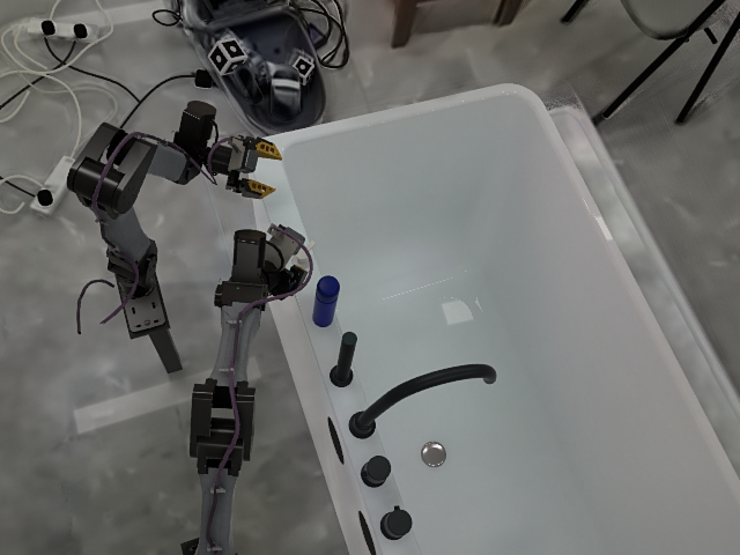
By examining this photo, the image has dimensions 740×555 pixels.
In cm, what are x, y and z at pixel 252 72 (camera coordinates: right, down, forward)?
(-39.1, -68.4, 240.1)

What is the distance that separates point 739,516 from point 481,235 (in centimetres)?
93.7

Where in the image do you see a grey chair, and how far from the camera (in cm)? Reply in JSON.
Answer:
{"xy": [686, 17], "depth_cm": 214.2}

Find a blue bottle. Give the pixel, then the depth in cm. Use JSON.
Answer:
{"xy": [325, 319], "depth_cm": 145.1}

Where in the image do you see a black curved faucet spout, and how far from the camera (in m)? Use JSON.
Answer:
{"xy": [363, 421], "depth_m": 1.353}

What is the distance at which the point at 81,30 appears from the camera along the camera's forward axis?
91.85 inches

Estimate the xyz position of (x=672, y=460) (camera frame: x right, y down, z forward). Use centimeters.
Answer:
(66.6, 40.4, 158.7)

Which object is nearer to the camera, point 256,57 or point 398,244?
point 398,244

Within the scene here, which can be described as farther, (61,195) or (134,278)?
(61,195)

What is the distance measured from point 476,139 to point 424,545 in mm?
1036

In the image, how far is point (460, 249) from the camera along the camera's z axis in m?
2.057

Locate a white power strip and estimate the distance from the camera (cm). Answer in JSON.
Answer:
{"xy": [57, 193], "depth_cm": 212.9}

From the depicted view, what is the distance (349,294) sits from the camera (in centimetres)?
200.7

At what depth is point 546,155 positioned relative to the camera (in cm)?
178.5

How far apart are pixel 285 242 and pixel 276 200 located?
263 mm

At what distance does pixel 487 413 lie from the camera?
6.439ft

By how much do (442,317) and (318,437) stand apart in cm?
50.6

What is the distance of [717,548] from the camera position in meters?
1.519

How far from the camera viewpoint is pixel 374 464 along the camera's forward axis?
1.319 meters

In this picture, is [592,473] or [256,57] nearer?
[592,473]

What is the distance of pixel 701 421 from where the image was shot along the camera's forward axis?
151.4 centimetres
